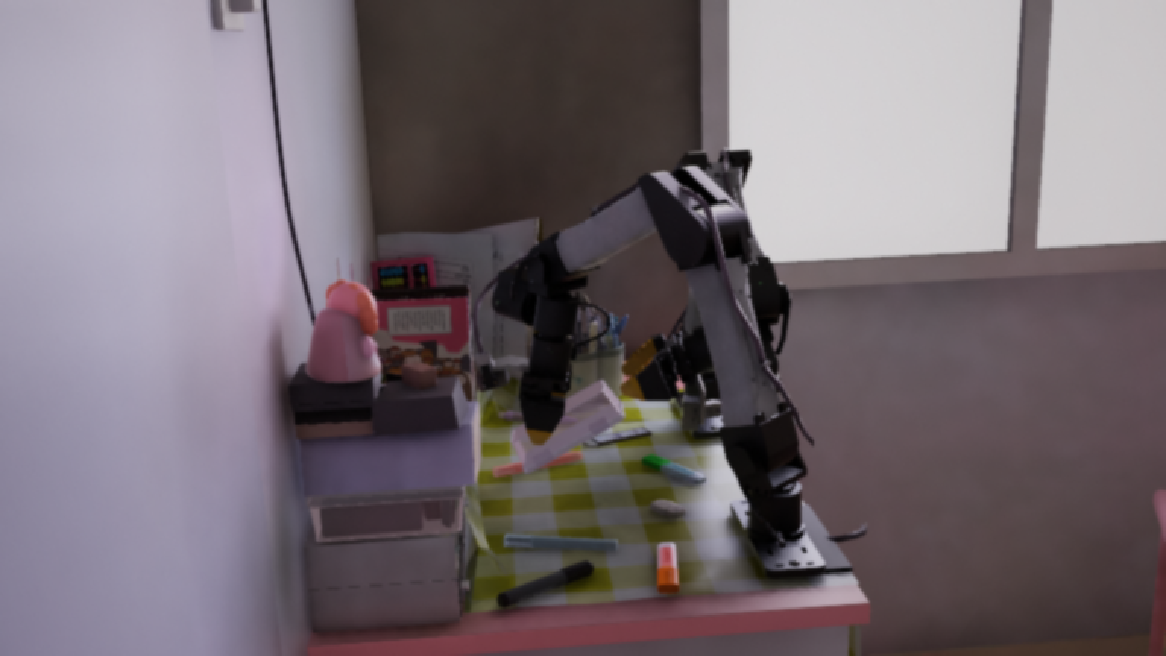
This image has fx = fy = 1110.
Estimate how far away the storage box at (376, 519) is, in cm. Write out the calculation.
True size: about 15.6 cm
Opposite edges: (313, 525), (462, 513)
Size in pixels = sqrt((462 - 313)^2 + (525 - 513)^2) = 149 px
Distance = focal length * true size / size in pixels = 1110 * 15.6 / 149 = 116.2 cm
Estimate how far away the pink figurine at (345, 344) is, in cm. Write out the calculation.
True size: about 10.3 cm
Opposite edges: (345, 281), (345, 382)
Size in pixels = 382 - 281 = 101 px
Distance = focal length * true size / size in pixels = 1110 * 10.3 / 101 = 113.2 cm
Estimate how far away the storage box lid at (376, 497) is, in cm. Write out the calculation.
True size: about 16.3 cm
Opposite edges: (306, 502), (464, 492)
Size in pixels = sqrt((464 - 306)^2 + (502 - 492)^2) = 158 px
Distance = focal length * true size / size in pixels = 1110 * 16.3 / 158 = 114.5 cm
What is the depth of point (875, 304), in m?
2.158
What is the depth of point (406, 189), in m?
2.027
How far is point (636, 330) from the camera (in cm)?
213.0
